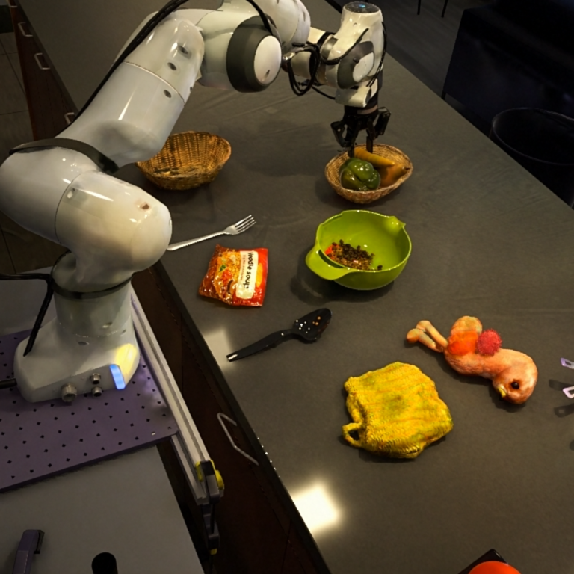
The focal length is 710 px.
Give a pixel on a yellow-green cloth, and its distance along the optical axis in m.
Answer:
[397,397], 1.191 m

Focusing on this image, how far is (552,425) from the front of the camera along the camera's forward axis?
1221 millimetres

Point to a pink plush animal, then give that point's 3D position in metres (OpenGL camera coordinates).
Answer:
(463, 346), at (0.311, -0.105, -1.256)

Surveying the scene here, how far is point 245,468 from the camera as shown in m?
1.319

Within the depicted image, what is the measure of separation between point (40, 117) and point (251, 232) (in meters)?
1.505

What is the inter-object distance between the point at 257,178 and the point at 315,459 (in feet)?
2.489

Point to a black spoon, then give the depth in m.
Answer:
(318, 322), 1.323 m

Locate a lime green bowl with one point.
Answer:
(392, 251)

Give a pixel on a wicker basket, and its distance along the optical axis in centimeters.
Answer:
(213, 156), 166.3 centimeters

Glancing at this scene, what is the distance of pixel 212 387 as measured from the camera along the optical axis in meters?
1.385

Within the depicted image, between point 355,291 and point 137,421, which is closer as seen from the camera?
point 137,421

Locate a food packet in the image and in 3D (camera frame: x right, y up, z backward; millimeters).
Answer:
(226,279), at (-116, 14, -1360)

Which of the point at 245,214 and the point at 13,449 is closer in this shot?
the point at 13,449

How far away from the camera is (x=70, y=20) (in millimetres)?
2166

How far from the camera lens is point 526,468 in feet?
3.785

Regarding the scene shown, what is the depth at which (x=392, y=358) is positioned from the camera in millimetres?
1298

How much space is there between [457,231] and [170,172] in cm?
66.6

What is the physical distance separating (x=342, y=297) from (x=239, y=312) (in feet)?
0.685

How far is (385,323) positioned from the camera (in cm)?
136.0

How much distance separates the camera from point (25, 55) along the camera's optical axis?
2.608 metres

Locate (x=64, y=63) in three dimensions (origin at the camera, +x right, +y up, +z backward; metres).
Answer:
(-0.616, 0.620, -1.974)

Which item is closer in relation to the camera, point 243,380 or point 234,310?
point 243,380

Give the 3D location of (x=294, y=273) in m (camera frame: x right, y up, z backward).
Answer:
(0.016, 0.028, -1.440)
